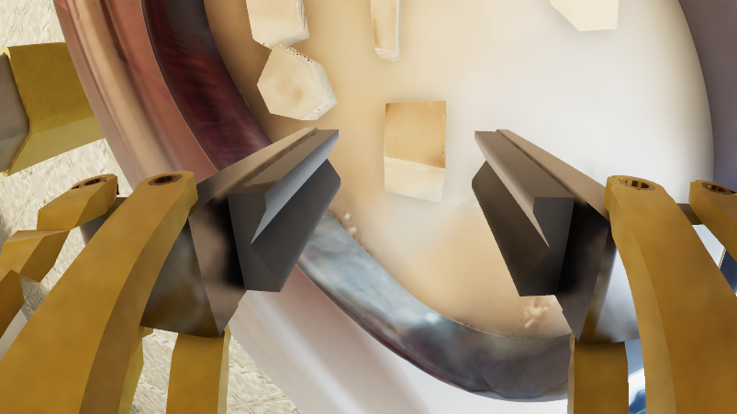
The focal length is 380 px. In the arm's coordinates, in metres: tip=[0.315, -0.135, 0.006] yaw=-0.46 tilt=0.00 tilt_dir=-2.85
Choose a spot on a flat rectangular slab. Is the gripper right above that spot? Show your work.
Flat rectangular slab: at (411, 147)
Where the gripper would land: (408, 134)
Error right in the picture ≈ 0.002 m
Error up in the picture ≈ -0.006 m
Picture right, in the arm's axes = (cos(yaw), sin(yaw)) = (cos(-0.46), sin(-0.46)) = (0.896, -0.444)
Picture up, in the arm's axes = (-sin(yaw), cos(yaw)) = (0.444, 0.896)
Move = error right · picture right + error up · picture up = 0.002 · (0.896, -0.444) + (-0.006) · (0.444, 0.896) = (-0.001, -0.006) m
Goal = tip + move = (0.315, -0.135) + (-0.001, -0.006) = (0.314, -0.141) m
Distance to move = √((-0.001)² + (-0.006)²) = 0.006 m
Lined up (within 0.02 m)? 0.006 < 0.02, so yes
